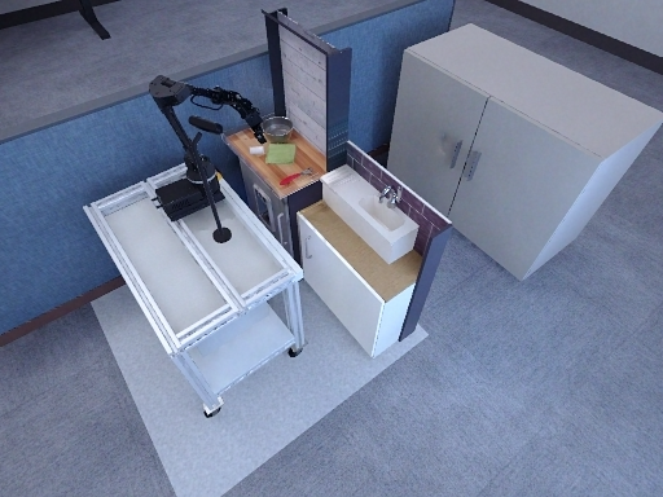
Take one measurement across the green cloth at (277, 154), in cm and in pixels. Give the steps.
Actual size ≈ 10.5 cm
Edges: (266, 154), (294, 154)
Size in the image = 294 − 266 = 28 px
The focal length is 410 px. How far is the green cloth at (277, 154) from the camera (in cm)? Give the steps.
Depth = focal length × actual size ÷ size in the image = 410 × 10.5 ÷ 28 = 153.8 cm
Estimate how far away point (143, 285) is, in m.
1.160
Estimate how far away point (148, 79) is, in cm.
289.4
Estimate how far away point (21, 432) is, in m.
1.436
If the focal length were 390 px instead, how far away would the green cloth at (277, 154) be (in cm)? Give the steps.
Depth = focal length × actual size ÷ size in the image = 390 × 10.5 ÷ 28 = 146.2 cm
